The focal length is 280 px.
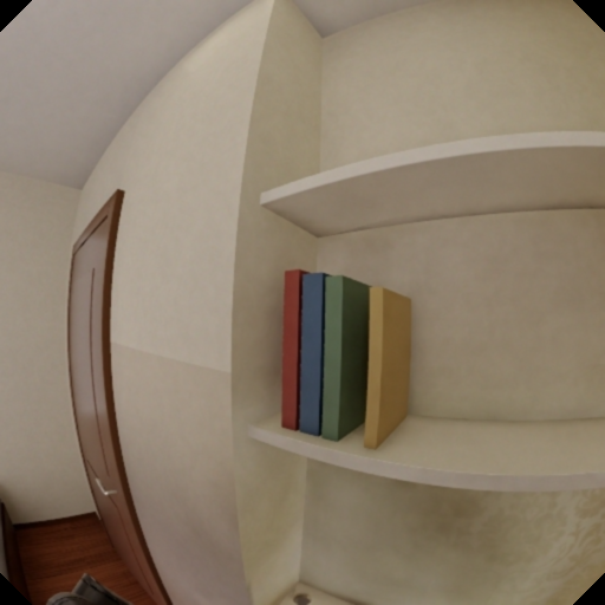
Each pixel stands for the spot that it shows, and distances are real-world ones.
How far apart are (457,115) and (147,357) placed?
33.13 inches

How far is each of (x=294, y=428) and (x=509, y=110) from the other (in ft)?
2.33

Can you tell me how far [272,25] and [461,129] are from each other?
496 millimetres

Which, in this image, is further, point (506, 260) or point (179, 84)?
point (179, 84)

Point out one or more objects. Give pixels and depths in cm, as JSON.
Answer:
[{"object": "book", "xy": [395, 350], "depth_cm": 36.4}]

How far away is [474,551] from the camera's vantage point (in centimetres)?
31.6

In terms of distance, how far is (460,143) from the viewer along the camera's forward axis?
252 mm

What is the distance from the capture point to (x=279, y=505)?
1.525ft

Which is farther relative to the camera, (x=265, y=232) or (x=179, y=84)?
(x=179, y=84)

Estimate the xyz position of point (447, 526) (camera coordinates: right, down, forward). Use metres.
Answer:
(0.279, 0.431, 0.364)

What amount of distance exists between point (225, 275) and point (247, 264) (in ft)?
0.12

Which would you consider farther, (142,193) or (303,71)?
(142,193)

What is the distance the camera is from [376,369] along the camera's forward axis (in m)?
0.32

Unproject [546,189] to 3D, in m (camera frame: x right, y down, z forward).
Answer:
(0.353, -0.163, 0.271)

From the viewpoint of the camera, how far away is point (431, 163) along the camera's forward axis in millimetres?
281

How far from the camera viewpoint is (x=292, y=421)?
387 mm

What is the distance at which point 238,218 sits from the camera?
1.272 ft

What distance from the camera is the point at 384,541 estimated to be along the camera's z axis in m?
0.43
